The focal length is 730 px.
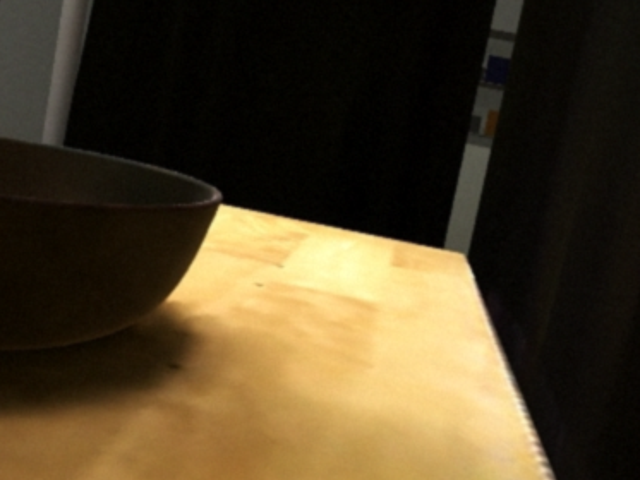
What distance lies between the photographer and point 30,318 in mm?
252

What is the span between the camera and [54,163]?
1.252 ft

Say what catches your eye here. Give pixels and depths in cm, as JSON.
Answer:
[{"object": "dark bowl", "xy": [0, 206], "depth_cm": 22.8}]

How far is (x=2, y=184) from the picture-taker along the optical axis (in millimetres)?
374

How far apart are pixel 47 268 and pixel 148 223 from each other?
35 millimetres

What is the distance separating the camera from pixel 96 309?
0.264 meters

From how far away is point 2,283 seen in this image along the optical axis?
24.0 cm

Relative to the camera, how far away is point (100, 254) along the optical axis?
0.824ft

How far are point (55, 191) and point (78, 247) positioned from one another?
15.0cm

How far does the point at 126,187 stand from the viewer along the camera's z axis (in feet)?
1.240

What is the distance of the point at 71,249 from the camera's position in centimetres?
24.4

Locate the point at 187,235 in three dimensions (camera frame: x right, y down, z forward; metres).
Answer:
(-0.053, -0.002, 0.283)

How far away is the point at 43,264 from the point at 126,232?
1.07 inches

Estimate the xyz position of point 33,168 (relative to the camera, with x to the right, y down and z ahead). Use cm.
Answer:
(-14.8, -3.7, 37.9)
